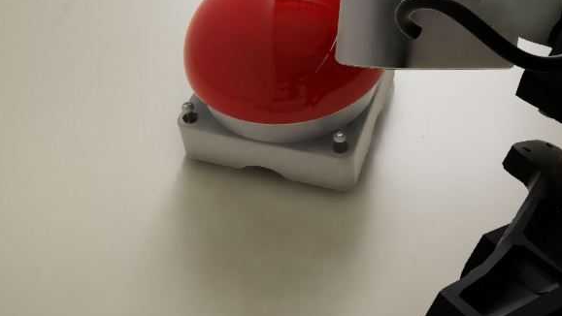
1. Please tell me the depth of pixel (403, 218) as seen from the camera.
Approx. 270 millimeters
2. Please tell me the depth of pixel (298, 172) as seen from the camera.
Approx. 282 millimeters
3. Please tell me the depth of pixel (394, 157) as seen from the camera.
Approx. 292 millimeters
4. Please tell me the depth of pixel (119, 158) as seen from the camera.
Approx. 309 millimeters
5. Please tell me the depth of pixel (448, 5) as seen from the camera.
Approx. 123 millimeters
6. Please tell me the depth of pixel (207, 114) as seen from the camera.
Approx. 291 millimeters
